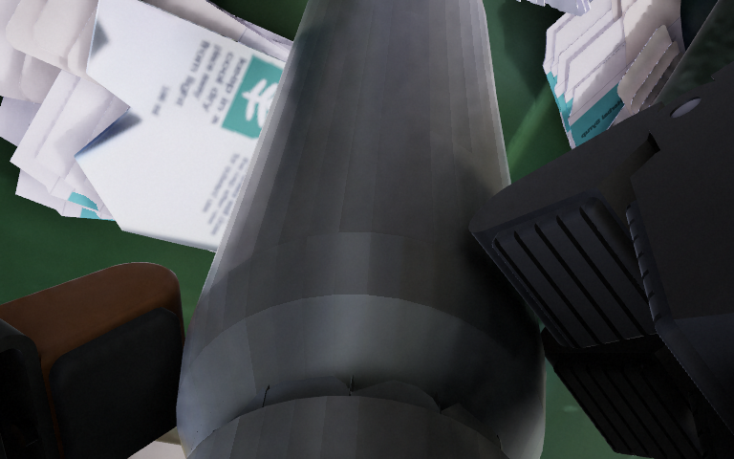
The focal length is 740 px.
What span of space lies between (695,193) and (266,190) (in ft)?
0.249

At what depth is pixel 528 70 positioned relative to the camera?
1.498 ft

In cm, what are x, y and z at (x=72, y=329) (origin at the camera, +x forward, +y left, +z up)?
(10.9, 4.3, -1.5)

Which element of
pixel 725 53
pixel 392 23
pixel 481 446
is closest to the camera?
pixel 481 446

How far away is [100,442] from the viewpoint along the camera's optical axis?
0.366ft

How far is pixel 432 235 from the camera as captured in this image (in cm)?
11.0

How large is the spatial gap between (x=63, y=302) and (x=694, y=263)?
9.2 cm

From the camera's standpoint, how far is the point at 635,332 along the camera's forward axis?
0.322 ft

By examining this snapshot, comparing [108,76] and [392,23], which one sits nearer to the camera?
[392,23]

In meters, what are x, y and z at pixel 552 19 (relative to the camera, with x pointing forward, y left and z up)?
(0.448, -0.112, 0.127)

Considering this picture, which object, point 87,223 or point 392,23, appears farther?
point 87,223

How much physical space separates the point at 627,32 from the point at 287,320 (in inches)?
15.95

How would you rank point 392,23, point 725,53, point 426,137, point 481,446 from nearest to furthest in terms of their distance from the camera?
point 481,446 < point 426,137 < point 392,23 < point 725,53

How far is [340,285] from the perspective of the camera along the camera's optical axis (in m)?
0.100

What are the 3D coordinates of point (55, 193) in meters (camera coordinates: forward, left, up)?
(0.317, 0.133, 0.015)

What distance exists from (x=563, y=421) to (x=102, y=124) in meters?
0.321

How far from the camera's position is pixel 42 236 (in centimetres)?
36.5

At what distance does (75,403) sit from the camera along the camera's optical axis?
106 millimetres

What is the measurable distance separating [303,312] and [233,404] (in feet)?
0.049

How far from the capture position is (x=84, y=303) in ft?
0.378

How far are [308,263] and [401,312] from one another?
1.6cm

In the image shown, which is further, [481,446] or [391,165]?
[391,165]

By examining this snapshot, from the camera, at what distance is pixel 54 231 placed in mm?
367
